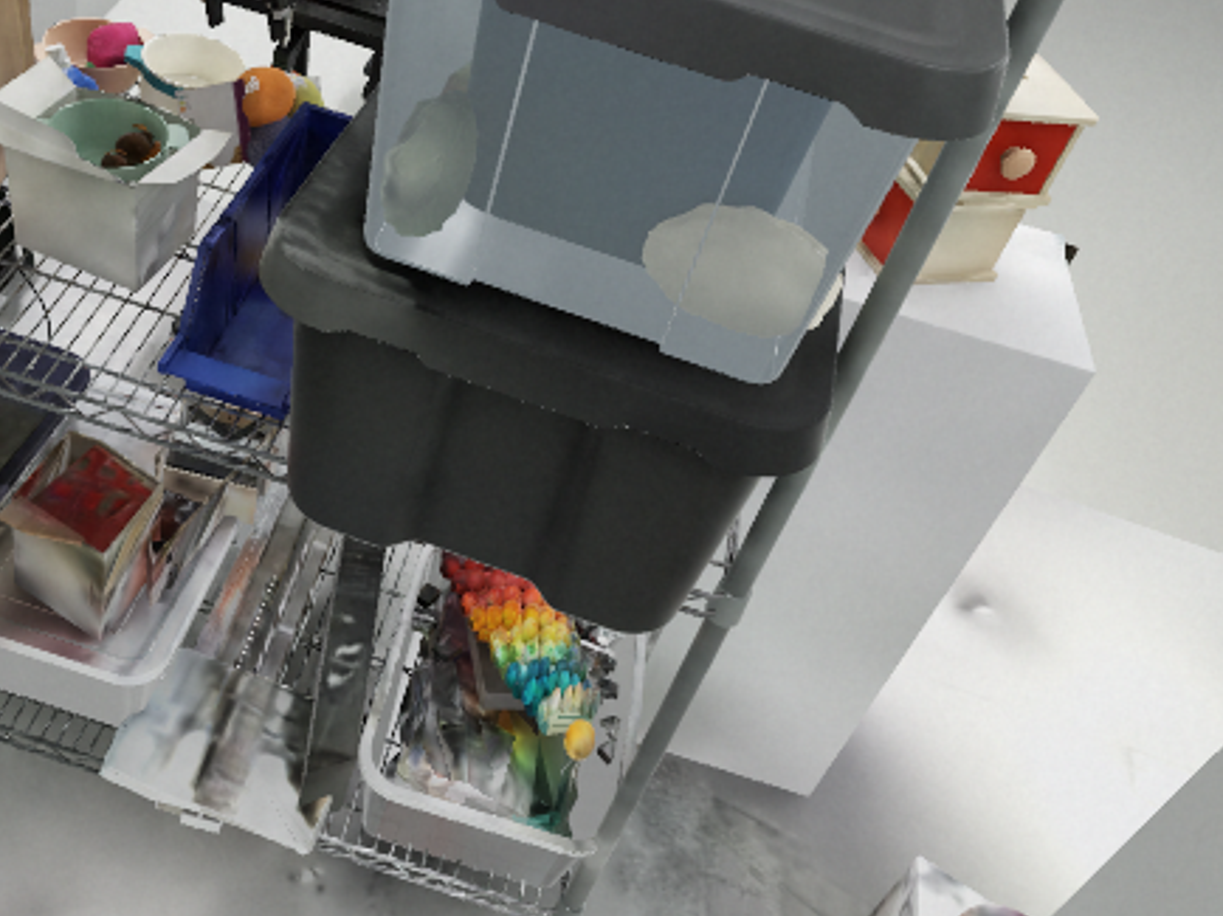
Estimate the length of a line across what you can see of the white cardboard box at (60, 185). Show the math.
Physical span ≈ 17.7 cm
Edges: (33, 250), (101, 90)
Apparent span = sqrt((101 - 33)^2 + (250 - 90)^2) = 174 px
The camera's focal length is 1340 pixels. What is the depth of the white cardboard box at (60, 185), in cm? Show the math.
Distance = focal length * physical span / apparent span = 1340 * 17.7 / 174 = 136.3 cm
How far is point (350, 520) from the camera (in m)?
1.14
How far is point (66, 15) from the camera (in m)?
2.94
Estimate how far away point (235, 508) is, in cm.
167.6
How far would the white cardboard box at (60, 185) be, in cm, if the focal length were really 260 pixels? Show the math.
Distance = focal length * physical span / apparent span = 260 * 17.7 / 174 = 26.4 cm
